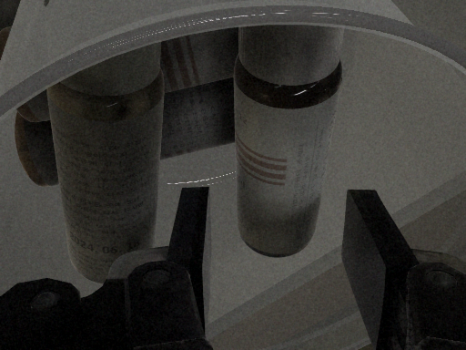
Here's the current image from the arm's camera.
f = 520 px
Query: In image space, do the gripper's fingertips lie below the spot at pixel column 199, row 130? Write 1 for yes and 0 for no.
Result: 1.
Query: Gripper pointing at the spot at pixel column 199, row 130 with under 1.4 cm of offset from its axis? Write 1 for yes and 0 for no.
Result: 0
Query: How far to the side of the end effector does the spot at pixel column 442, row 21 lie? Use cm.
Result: Right: 5 cm.
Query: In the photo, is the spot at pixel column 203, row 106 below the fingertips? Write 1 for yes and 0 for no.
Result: 0.
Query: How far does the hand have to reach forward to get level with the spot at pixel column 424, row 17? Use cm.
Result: Approx. 4 cm.
